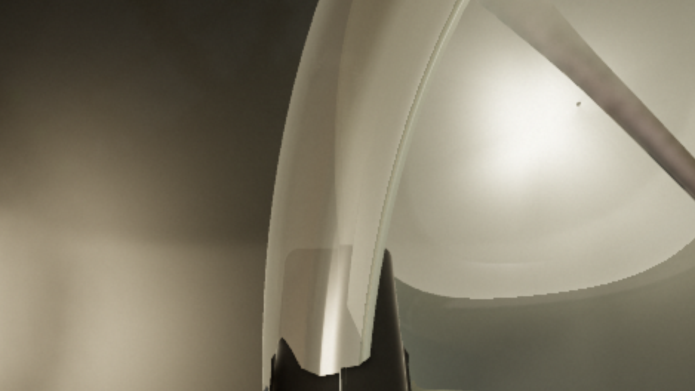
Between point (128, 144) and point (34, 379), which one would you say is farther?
point (34, 379)

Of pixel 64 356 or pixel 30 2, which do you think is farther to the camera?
pixel 64 356

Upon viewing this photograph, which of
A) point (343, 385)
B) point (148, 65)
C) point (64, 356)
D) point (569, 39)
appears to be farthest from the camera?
point (64, 356)

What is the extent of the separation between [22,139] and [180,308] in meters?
0.05

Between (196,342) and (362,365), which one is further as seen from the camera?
(196,342)

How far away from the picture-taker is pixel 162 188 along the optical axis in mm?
197

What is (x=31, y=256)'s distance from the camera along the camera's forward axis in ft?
0.64

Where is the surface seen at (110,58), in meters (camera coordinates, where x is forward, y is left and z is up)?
(0.181, 0.048, 0.028)

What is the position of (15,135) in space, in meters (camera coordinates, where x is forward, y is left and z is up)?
(0.184, 0.068, 0.012)

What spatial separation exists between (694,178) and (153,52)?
0.11 m

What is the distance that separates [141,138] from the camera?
190 mm

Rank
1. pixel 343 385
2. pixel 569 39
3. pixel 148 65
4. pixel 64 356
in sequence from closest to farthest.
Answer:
pixel 343 385 → pixel 569 39 → pixel 148 65 → pixel 64 356

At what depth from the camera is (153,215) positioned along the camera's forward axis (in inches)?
7.83

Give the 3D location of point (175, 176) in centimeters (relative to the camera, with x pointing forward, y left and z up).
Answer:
(19.6, 3.8, 0.4)

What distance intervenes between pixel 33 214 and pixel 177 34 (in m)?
0.05

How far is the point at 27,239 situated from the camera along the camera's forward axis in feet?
0.64

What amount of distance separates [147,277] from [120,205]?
0.02 metres

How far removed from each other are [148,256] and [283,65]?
5.4cm

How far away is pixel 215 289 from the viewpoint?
0.21 meters

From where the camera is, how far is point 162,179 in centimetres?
19.6

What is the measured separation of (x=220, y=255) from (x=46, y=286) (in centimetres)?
3.9

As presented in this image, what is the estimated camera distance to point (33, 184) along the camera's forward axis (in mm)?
189

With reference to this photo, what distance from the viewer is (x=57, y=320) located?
205 millimetres
